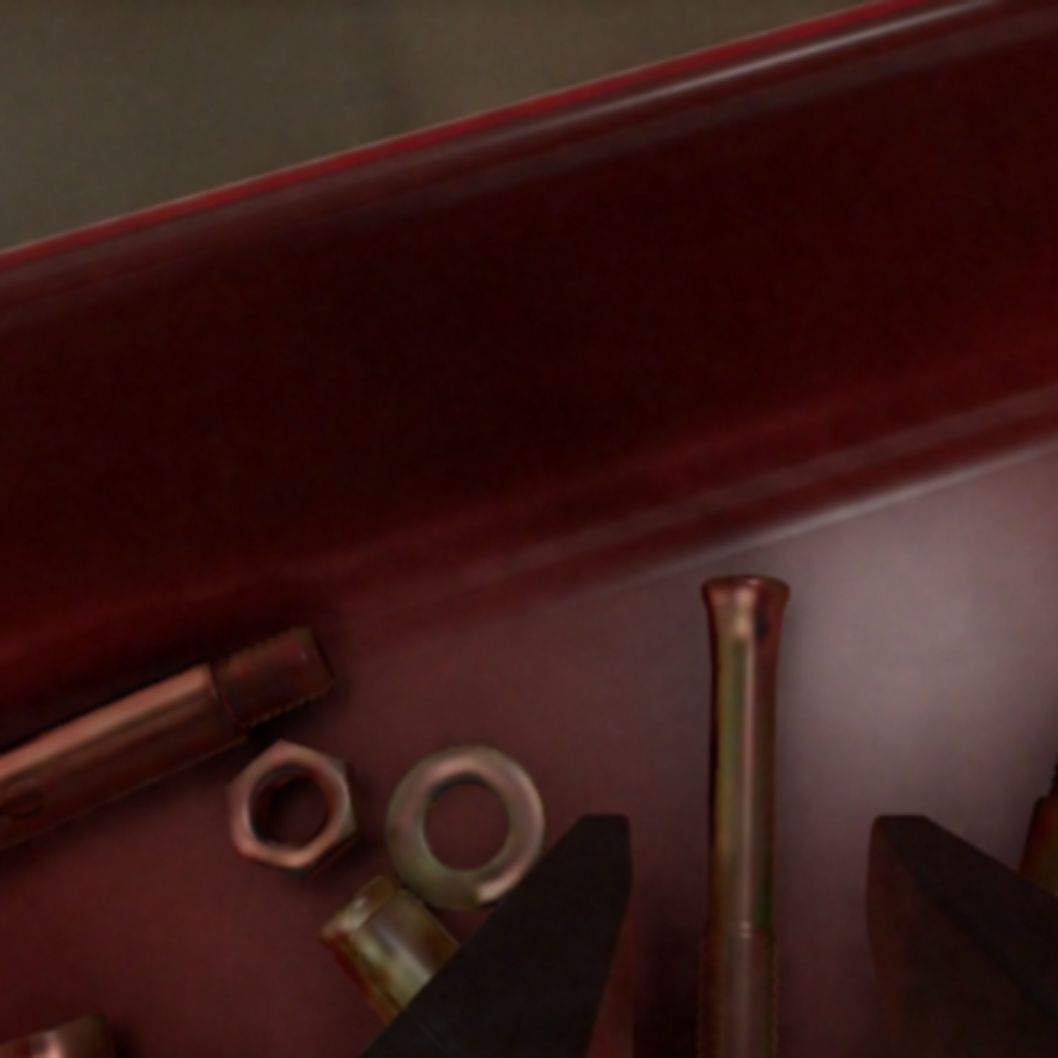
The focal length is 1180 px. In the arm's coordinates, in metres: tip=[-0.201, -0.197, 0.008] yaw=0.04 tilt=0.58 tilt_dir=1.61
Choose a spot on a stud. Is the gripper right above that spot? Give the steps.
Stud: at (740, 721)
Where the gripper would land: (732, 875)
Gap right in the picture: about 0.002 m
Gap up in the picture: about 0.014 m
Picture right, in the arm's axes = (cos(yaw), sin(yaw)) = (cos(0.04), sin(0.04)) = (0.999, 0.040)
Picture up, in the arm's axes = (-sin(yaw), cos(yaw)) = (-0.040, 0.999)
Move = gap right * picture right + gap up * picture up = 0.002 * (0.999, 0.040) + 0.014 * (-0.040, 0.999) = (0.001, 0.014) m
New position = tip + move = (-0.201, -0.197) + (0.001, 0.014) = (-0.200, -0.183) m
Distance to move = sqrt(0.001^2 + 0.014^2) = 0.014 m
Lined up (within 0.02 m)? 0.014 < 0.02, so yes
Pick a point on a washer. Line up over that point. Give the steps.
Washer: at (435, 878)
Where the gripper would land: (732, 875)
Gap right in the picture: about -0.028 m
Gap up in the picture: about -0.001 m
Picture right, in the arm's axes = (cos(yaw), sin(yaw)) = (cos(0.04), sin(0.04)) = (0.999, 0.040)
Picture up, in the arm's axes = (-sin(yaw), cos(yaw)) = (-0.040, 0.999)
Move = gap right * picture right + gap up * picture up = -0.028 * (0.999, 0.040) + (-0.001) * (-0.040, 0.999) = (-0.028, -0.002) m
New position = tip + move = (-0.201, -0.197) + (-0.028, -0.002) = (-0.229, -0.199) m
Distance to move = sqrt((-0.028)^2 + (-0.002)^2) = 0.028 m
Lined up before the move (within 0.02 m)? 0.028 >= 0.02, so no
